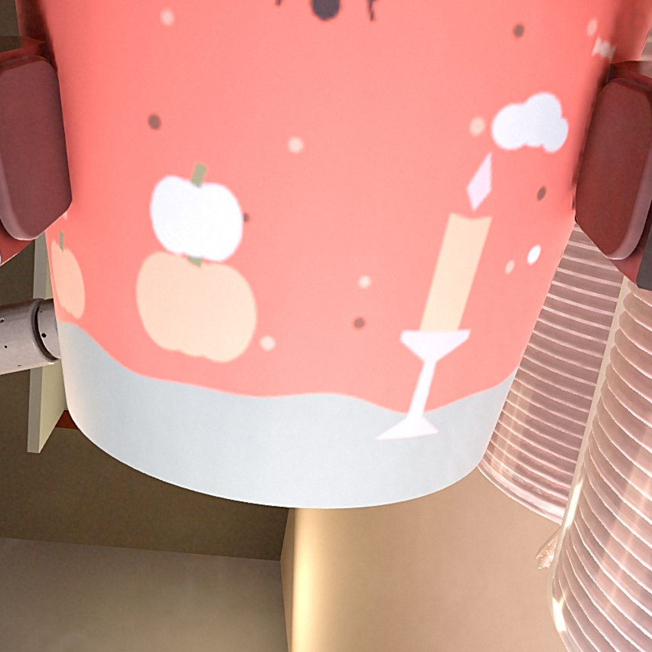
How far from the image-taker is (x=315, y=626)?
6.172ft

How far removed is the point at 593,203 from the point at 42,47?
0.11 meters

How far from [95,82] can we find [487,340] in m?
0.10

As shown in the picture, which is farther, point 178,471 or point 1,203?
point 178,471

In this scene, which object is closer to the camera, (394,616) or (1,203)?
(1,203)

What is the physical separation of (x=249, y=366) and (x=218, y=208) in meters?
0.03

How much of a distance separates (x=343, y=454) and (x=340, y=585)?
162.6 centimetres

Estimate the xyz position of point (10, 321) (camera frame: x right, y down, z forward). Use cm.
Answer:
(-41.5, -0.6, 85.8)

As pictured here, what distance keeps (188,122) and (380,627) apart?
1.32 metres

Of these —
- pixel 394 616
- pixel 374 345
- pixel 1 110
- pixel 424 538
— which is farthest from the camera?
pixel 394 616

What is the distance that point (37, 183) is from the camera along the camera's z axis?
0.12m

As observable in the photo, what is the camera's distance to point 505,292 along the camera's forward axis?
0.465ft

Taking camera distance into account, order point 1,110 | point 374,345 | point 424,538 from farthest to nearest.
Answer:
point 424,538 → point 374,345 → point 1,110

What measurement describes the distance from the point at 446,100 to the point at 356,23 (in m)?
0.02

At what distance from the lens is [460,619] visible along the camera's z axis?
91.0 centimetres

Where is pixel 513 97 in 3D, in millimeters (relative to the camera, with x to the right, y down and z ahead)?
(34, -42, 118)

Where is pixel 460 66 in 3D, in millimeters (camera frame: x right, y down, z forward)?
(23, -45, 112)

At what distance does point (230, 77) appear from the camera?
0.366 feet

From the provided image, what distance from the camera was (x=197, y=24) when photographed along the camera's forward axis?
0.11 m

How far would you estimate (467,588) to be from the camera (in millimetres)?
902

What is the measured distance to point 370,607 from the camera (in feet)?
4.44

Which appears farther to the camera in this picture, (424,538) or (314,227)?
(424,538)

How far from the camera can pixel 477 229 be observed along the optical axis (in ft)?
0.42
